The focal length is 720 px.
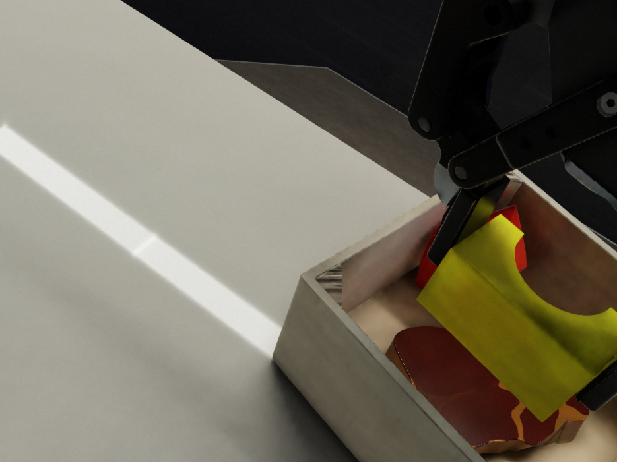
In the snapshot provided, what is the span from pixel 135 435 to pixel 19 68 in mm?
228

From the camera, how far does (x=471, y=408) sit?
0.30 m

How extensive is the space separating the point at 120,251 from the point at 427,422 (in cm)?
16.6

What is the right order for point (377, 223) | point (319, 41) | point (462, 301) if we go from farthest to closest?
point (319, 41) > point (377, 223) > point (462, 301)

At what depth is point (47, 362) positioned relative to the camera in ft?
0.96

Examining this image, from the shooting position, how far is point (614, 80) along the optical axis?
6.87 inches

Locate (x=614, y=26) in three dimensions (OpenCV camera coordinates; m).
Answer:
(0.074, -0.050, 0.174)

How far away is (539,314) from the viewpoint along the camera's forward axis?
0.23 metres

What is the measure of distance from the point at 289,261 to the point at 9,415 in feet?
0.47

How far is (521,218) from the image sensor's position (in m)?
0.34

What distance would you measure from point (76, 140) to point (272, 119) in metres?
0.11

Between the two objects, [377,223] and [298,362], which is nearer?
[298,362]

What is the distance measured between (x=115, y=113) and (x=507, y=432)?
257mm

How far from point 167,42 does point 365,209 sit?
16.7cm

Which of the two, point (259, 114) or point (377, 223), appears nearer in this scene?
point (377, 223)

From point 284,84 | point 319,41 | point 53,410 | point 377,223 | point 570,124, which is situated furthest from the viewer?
point 319,41

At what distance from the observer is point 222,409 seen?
0.970 ft

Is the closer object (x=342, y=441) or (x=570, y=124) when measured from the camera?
(x=570, y=124)

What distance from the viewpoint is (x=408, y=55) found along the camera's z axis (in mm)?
2040

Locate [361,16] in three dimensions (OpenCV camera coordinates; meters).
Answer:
(0.157, -0.633, 2.120)

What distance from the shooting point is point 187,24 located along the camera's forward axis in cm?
190.6

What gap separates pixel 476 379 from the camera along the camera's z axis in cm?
31.5

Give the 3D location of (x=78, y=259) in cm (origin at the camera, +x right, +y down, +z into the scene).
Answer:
(-10.5, 1.3, 32.7)
